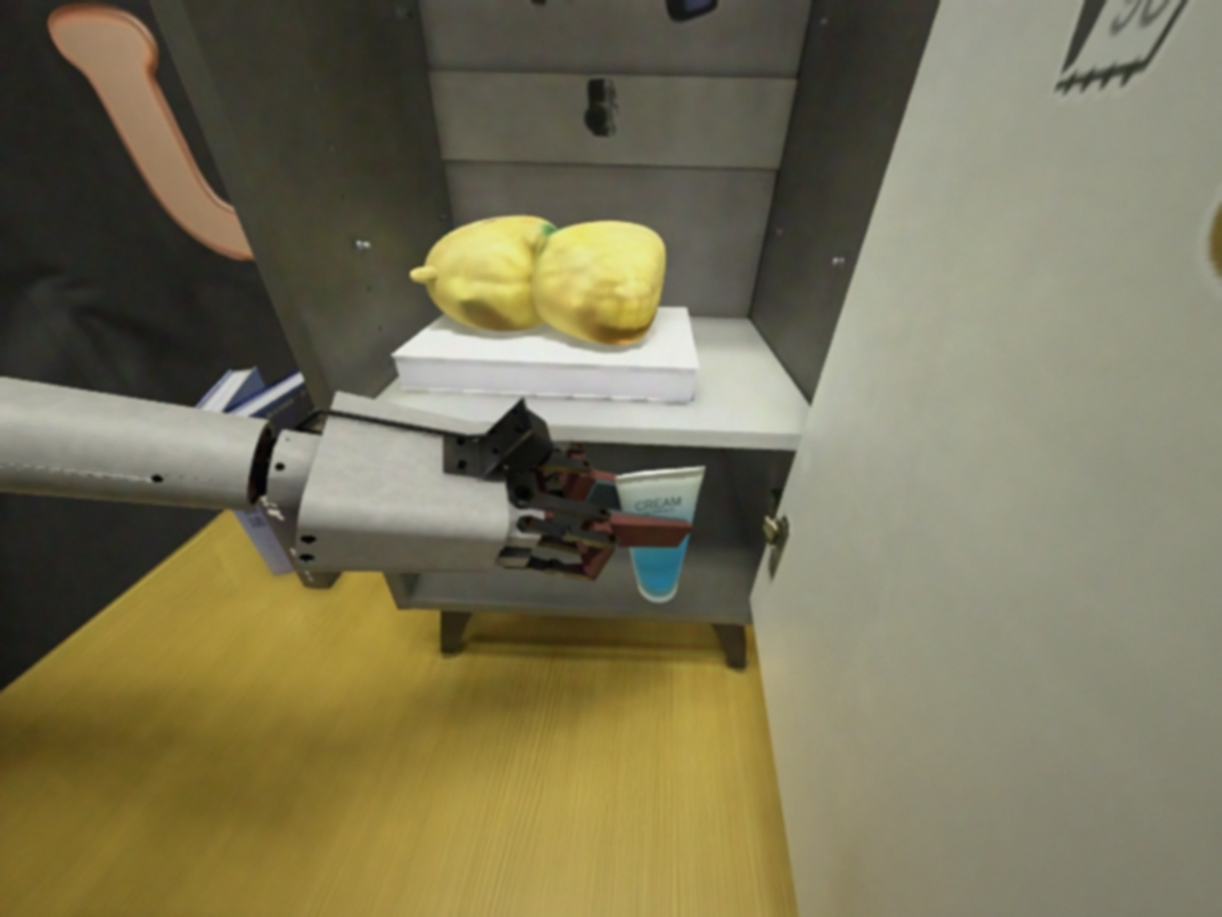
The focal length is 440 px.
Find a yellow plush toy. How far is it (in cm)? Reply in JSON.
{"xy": [605, 298], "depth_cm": 33.5}
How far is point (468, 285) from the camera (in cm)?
36.0
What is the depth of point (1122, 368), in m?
0.107
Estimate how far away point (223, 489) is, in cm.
17.3
